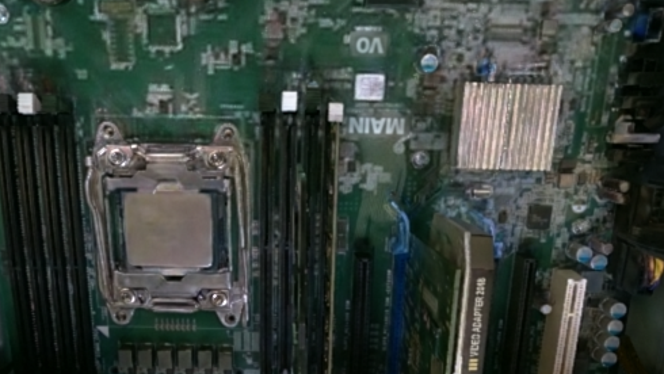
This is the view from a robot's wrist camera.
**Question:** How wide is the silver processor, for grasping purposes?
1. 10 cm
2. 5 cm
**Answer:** 2.

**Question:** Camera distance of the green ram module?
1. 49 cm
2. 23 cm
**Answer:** 2.

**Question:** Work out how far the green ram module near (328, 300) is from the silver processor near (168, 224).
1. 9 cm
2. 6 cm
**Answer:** 1.

